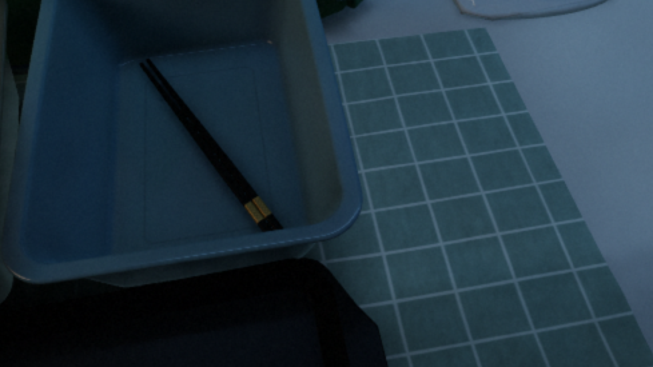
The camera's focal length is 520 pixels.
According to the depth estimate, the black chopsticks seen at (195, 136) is 18.3 in from the camera.
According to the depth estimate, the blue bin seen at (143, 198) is 17.4 in from the camera.
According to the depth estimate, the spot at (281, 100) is 19.5 in from the camera.
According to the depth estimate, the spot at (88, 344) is 14.9 in from the camera.
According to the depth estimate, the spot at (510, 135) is 18.9 in from the camera.
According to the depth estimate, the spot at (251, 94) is 19.7 in from the camera.
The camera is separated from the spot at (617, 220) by 17.1 in.
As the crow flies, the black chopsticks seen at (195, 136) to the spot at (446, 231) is 9.2 in.
